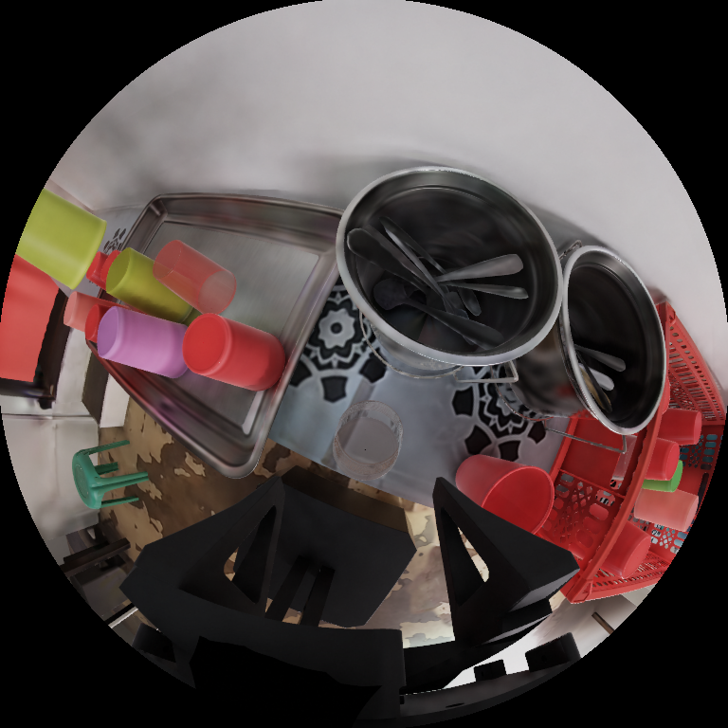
Ranking the clear cup @ [362, 442] and the translucent red cup @ [191, 284] by distance from the camera, which comes out farther?
Answer: the translucent red cup
How far away does the purple cup @ [124, 344] sit from the point where this was shot in inches? A rough figure will do.
Answer: roughly 7 inches
Compute the depth of the cutlery @ [496, 265] in camera coordinates. [inches] A rough figure will do.
Answer: roughly 7 inches
Depth reading at the red crate @ [593, 471] in inches? A rough figure will do.
Answer: roughly 7 inches
How far away from the viewer does the spot at pixel [391, 186] sit in inches? A rough figure will do.
Answer: roughly 6 inches
